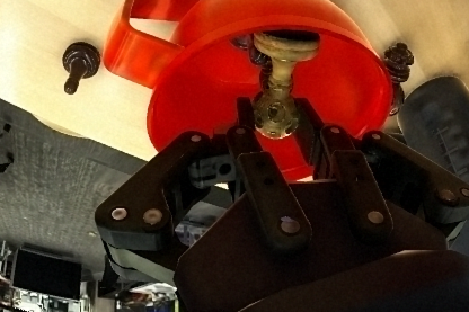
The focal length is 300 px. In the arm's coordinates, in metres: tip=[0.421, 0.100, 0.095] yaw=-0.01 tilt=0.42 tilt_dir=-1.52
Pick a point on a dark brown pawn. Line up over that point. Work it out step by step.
Dark brown pawn: at (76, 55)
Going straight down, the gripper lands at: (261, 62)
Offset right in the image: about -0.132 m
Offset up in the image: about 0.001 m
Image right, in the arm's axes = (cos(yaw), sin(yaw)) = (cos(-0.01), sin(-0.01)) = (1.000, -0.010)
Image up, in the arm's axes = (-sin(yaw), cos(yaw)) = (0.010, 1.000)
Move = offset right * image right + offset up * image up = -0.132 * (1.000, -0.010) + 0.001 * (0.010, 1.000) = (-0.132, 0.002) m
Goal = tip + move = (0.421, 0.100) + (-0.132, 0.002) = (0.289, 0.102) m
Length of the move = sqrt((-0.132)^2 + 0.002^2) = 0.132 m
Already lined up (within 0.02 m)? 0.132 >= 0.02, so no
